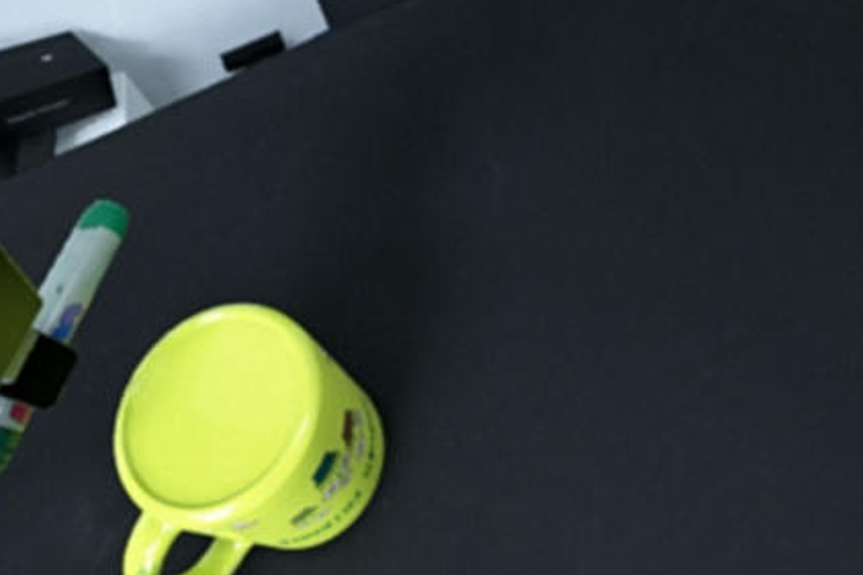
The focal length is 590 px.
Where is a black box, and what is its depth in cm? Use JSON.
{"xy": [48, 66], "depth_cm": 73.3}
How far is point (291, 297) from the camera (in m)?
0.35
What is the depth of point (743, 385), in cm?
27.2
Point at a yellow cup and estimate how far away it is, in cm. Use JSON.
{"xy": [209, 410], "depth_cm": 22.4}
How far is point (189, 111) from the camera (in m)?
0.47
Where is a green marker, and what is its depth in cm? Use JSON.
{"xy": [93, 238], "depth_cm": 21.8}
